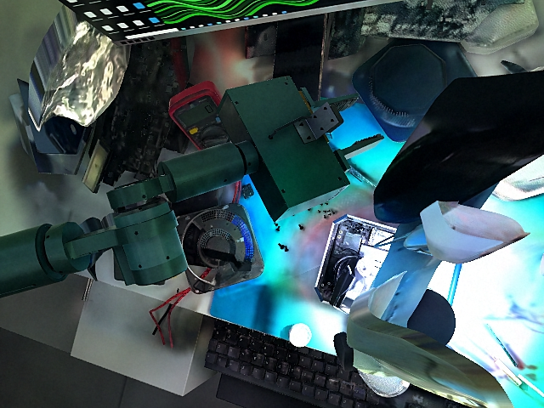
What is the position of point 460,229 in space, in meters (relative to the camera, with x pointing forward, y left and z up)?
(0.413, -0.160, -0.021)

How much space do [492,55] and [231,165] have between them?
416 millimetres

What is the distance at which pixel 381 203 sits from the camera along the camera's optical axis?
1.525 feet

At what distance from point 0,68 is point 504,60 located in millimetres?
835

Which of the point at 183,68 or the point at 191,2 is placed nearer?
the point at 191,2

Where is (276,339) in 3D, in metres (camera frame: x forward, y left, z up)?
(0.855, -0.008, -0.239)

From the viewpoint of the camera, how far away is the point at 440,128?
43.4cm

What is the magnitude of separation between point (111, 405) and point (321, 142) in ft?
4.64

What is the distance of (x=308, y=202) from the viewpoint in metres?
0.53

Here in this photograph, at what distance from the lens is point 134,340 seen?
852 millimetres

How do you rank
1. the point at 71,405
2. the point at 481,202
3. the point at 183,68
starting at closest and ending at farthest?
the point at 481,202 < the point at 183,68 < the point at 71,405

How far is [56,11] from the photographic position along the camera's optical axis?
855mm

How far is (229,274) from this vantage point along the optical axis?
0.71 metres

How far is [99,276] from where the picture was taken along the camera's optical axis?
2.578 ft

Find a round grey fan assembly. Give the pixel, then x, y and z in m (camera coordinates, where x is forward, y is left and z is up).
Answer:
(219, 253), at (0.717, 0.077, -0.073)

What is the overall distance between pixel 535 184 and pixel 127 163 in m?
0.57

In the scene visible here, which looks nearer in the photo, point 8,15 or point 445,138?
point 445,138

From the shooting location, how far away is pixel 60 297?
0.91m
